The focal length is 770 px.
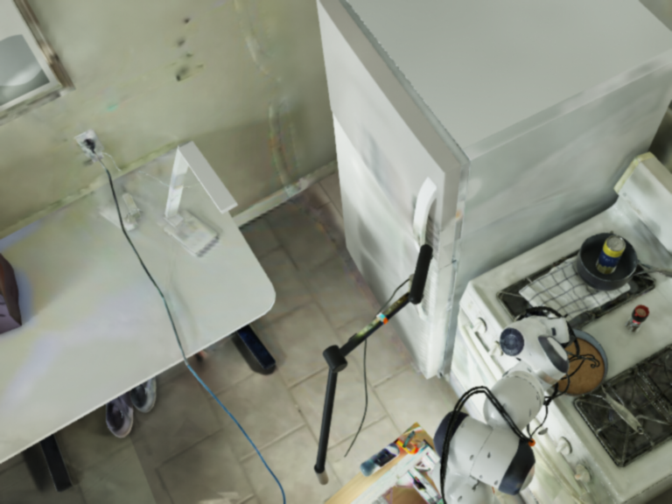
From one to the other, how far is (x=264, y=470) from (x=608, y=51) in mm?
2021

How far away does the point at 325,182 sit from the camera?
3.729 metres

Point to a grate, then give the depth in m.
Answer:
(591, 402), 2.152 m

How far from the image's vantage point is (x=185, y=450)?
314.0 centimetres

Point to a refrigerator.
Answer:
[436,204]

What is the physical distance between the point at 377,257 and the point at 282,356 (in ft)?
2.248

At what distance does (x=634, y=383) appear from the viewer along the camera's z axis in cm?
216.7

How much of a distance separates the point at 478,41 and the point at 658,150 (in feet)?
2.723

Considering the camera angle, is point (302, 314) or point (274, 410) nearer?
point (274, 410)

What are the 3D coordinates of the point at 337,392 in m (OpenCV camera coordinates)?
(0.005, 0.586, 3.208)

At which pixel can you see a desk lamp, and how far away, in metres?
(191, 239), 2.746 metres

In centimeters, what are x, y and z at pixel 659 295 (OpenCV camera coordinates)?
(97.9, 13.1, 233.0)

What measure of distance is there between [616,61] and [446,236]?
63.0 cm

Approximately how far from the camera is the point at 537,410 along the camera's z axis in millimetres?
1670

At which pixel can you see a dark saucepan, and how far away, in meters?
(591, 276), 2.259 meters

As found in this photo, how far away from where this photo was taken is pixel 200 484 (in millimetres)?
3068

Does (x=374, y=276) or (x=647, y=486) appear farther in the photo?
(x=374, y=276)

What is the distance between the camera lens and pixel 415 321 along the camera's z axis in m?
2.843

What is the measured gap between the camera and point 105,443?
10.437ft

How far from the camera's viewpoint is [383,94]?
6.536 feet

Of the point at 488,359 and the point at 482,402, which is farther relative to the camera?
the point at 482,402
